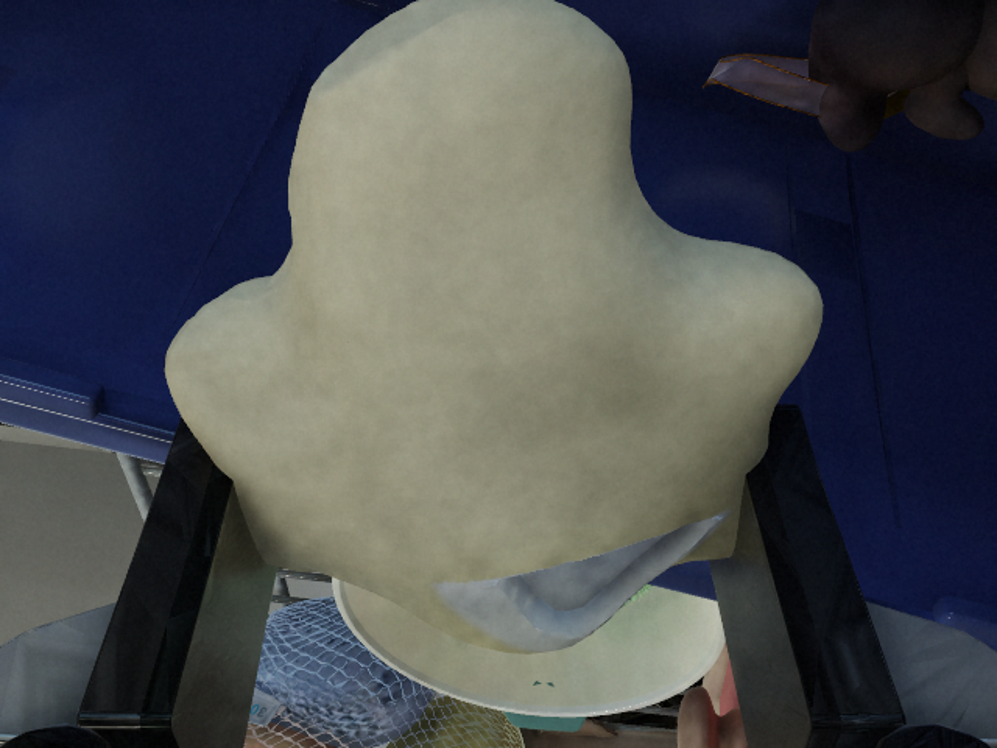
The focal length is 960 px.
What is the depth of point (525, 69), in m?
0.07
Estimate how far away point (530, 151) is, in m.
0.07
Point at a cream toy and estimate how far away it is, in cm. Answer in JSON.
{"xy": [461, 195], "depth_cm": 7.1}
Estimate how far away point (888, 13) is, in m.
0.19
